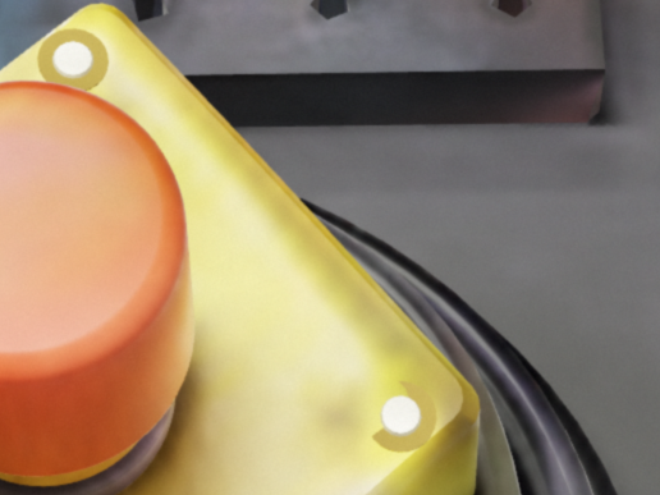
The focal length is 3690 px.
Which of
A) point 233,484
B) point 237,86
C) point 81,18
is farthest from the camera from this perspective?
point 237,86

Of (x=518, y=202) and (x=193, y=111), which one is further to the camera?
(x=518, y=202)

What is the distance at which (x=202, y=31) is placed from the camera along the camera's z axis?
20.33 inches

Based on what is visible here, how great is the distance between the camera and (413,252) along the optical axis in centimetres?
51.3

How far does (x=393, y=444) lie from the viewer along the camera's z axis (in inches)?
16.70

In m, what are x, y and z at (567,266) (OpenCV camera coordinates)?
(0.033, 0.003, 0.512)

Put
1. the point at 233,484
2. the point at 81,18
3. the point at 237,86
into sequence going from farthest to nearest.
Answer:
1. the point at 237,86
2. the point at 81,18
3. the point at 233,484

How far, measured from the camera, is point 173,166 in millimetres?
442

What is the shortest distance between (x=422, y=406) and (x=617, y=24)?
0.122 metres

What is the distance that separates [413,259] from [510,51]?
32 mm

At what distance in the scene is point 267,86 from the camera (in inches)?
20.28

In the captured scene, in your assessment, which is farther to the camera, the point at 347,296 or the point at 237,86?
the point at 237,86

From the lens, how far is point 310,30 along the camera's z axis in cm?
51.7

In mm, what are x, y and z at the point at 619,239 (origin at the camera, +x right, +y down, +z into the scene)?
(40, -1, 514)

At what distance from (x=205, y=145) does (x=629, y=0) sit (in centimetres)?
11.2

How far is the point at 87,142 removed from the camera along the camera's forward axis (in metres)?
0.394

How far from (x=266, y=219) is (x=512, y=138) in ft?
0.300

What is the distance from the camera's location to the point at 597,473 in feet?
1.594

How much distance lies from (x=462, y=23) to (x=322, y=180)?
0.029 meters

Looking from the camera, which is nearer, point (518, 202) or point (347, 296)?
point (347, 296)

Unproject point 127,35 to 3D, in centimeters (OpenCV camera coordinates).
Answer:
(-2.5, -2.6, 45.1)

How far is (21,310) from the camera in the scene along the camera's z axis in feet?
1.260
